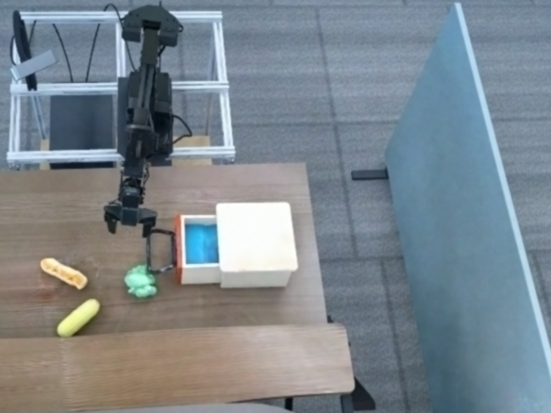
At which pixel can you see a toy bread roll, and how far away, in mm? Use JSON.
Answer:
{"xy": [69, 272], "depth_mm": 1693}

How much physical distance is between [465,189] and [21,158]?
3.462ft

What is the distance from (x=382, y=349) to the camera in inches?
98.15

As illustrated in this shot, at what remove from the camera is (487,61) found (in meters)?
3.045

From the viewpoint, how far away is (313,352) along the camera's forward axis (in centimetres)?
157.2

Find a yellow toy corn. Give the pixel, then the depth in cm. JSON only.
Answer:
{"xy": [84, 312], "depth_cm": 164.9}

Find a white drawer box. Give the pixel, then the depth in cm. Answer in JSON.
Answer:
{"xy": [264, 235], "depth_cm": 169.6}

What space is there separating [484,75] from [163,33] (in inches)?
69.48

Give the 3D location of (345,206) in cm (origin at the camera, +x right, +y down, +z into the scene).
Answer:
(22.4, -0.1, 269.9)

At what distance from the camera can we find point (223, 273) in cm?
168.7

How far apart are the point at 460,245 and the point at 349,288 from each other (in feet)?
1.715

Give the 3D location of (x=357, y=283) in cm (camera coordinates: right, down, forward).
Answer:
(24.8, 23.4, 258.0)

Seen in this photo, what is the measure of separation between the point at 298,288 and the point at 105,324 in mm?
403

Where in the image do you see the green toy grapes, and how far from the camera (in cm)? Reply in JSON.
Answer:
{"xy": [139, 277], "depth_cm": 168.6}

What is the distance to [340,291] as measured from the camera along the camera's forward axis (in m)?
2.560

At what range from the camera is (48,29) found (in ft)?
9.417

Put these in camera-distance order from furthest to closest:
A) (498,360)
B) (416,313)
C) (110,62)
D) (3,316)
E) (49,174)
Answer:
1. (110,62)
2. (416,313)
3. (498,360)
4. (49,174)
5. (3,316)

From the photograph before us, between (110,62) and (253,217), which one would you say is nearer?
(253,217)

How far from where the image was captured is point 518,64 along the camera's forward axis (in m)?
3.057

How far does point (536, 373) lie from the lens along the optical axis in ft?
5.735

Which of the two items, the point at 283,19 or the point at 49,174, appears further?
the point at 283,19
